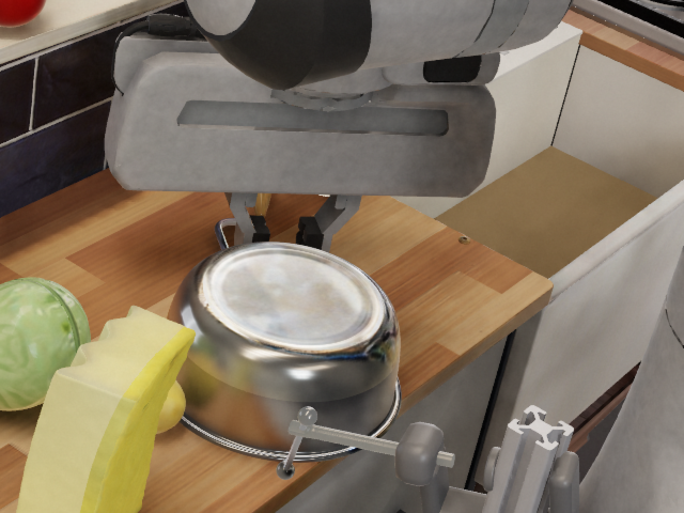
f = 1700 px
1. How far off is the yellow sponge at (95,473) from whoever took this picture?
About 674mm
2. Give the depth of the surface at (111,347) relative to the camera.
About 675mm
3. So how much further back is the surface at (207,83) than the surface at (381,30), then?
About 147mm
4. Which one is less deep in the scene, the surface at (388,214) or the surface at (642,177)?
The surface at (388,214)
5. Find the distance between the surface at (408,339) and the camera.
About 898mm
6. Depth of the surface at (285,174) from the viewer?
About 875mm
